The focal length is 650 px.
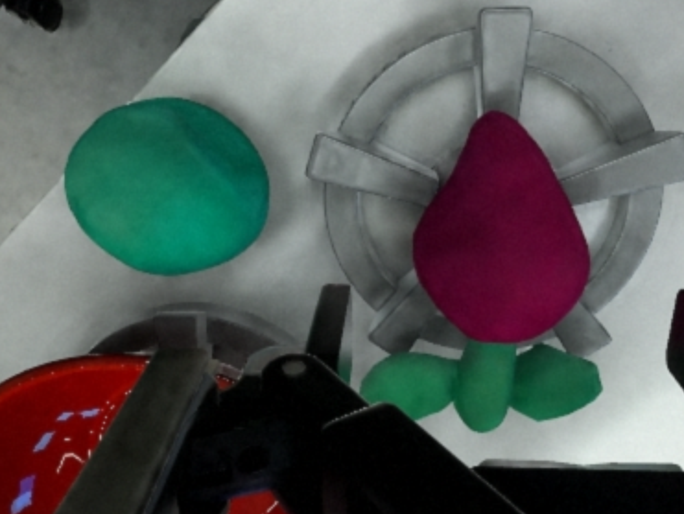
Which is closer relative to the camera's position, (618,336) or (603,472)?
(603,472)

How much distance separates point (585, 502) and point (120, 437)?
65 mm

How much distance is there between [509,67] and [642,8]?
59 millimetres

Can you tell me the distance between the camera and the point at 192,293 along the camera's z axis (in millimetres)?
287

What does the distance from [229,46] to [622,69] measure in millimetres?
148

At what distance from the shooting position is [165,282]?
0.939ft

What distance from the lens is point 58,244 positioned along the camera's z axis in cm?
28.4

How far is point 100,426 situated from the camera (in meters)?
0.282

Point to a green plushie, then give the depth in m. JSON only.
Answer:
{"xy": [150, 210], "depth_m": 0.214}

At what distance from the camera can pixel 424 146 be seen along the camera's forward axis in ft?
0.800

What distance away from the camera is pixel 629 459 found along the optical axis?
29.7 cm

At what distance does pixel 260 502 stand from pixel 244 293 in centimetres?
9.3

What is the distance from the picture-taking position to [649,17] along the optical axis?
0.229m

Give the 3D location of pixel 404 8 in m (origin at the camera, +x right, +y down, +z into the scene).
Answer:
(0.023, -0.092, 0.236)

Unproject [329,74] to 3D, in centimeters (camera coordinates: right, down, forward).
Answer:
(-0.5, -7.0, 24.7)

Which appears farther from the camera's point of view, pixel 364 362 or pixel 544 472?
pixel 364 362

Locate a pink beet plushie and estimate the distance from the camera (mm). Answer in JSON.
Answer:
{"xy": [498, 194], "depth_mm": 197}

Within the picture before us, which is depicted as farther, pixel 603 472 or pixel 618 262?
pixel 618 262

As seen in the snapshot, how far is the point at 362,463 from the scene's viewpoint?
3.42 inches
